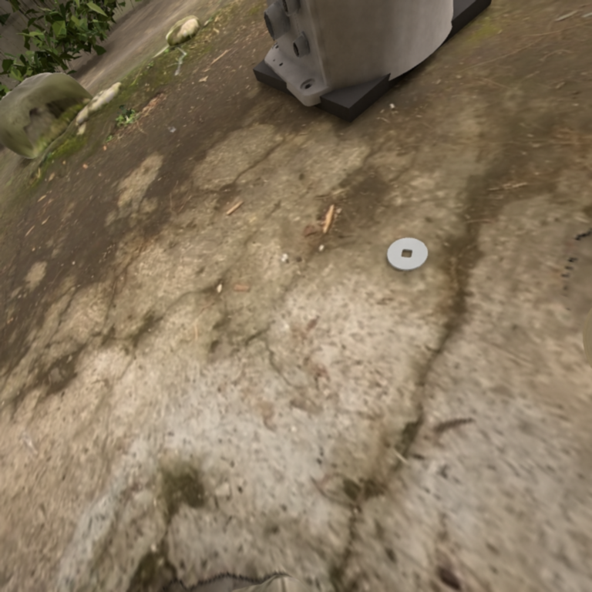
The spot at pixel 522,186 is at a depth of 0.14 metres.
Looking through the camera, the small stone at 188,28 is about 0.45 metres away.
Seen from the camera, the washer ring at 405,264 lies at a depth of 0.15 metres.
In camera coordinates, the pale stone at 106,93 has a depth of 0.47 metres.
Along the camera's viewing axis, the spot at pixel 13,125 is 0.48 metres out.
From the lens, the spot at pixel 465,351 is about 0.12 metres away.
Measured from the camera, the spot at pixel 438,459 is 0.11 metres away.
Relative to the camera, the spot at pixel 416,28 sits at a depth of 0.19 metres.
